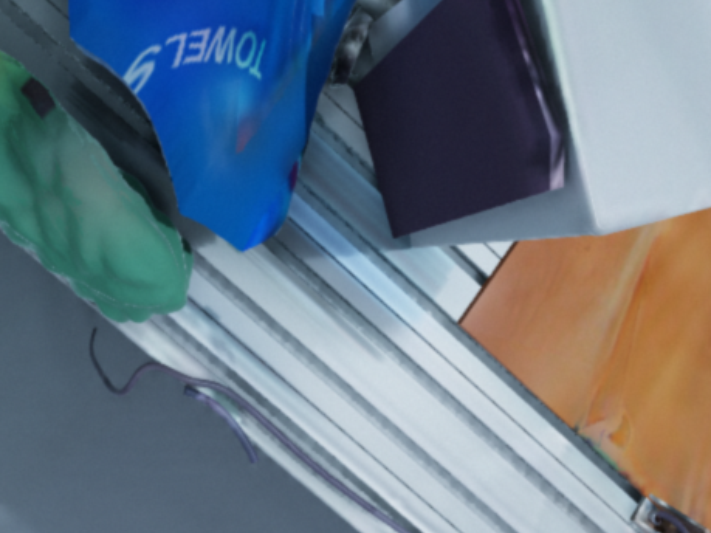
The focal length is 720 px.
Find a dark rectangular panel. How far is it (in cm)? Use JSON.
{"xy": [429, 137], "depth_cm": 45.0}
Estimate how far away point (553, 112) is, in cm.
34.8
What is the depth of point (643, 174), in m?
0.36
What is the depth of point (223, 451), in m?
1.23
